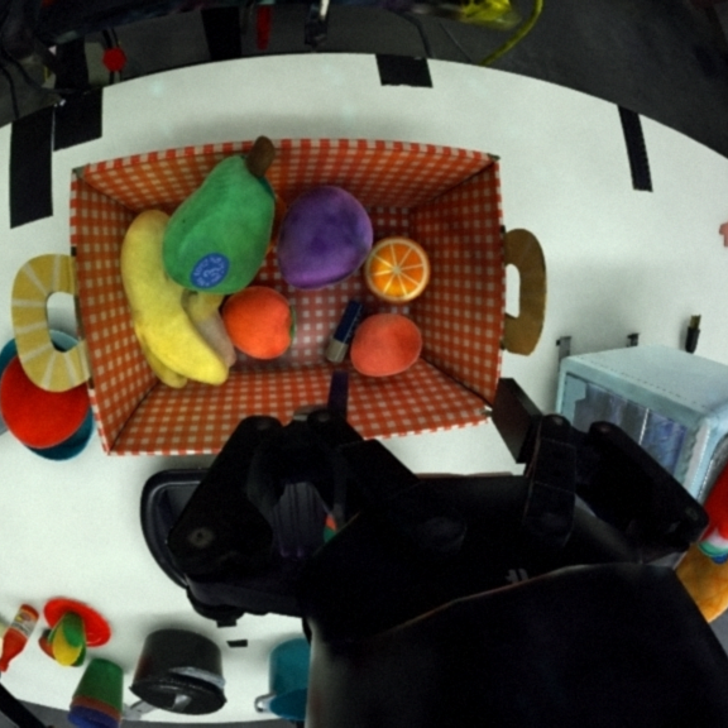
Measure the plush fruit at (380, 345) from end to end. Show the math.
Physical size ≈ 4.9 cm
Edge pixels: (351, 345), (422, 345)
Size in the image = 422 − 351 = 71 px
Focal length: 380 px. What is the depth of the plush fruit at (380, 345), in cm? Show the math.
Depth = focal length × physical size / size in the image = 380 × 4.9 / 71 = 26.2 cm
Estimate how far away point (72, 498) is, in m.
0.308
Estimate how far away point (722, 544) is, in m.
0.168
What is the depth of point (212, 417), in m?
0.243
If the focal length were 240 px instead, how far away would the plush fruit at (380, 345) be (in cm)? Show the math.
Depth = focal length × physical size / size in the image = 240 × 4.9 / 71 = 16.6 cm
